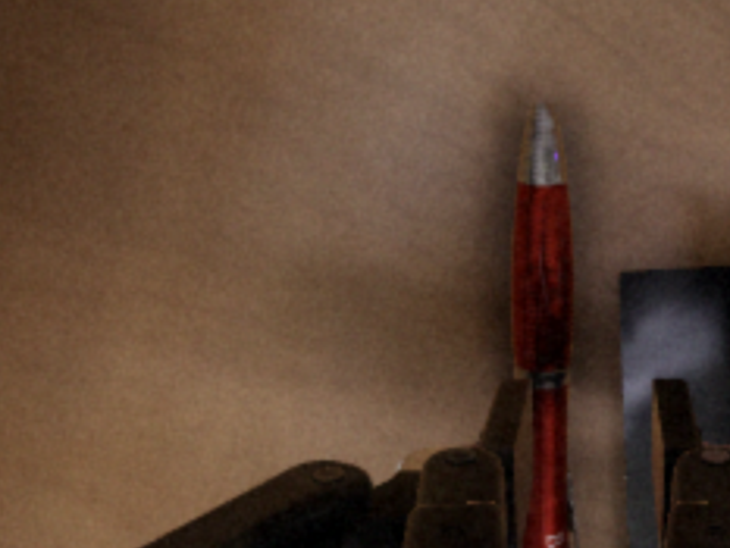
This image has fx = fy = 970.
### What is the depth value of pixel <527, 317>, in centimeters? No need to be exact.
19 cm from the camera.

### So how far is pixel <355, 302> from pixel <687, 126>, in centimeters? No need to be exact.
Close to 8 cm.

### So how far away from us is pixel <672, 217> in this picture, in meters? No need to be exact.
Pixel <672, 217> sits about 0.19 m away.

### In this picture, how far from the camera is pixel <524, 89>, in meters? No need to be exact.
0.19 m.

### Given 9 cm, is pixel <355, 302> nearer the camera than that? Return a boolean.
false

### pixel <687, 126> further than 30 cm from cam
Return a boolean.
false

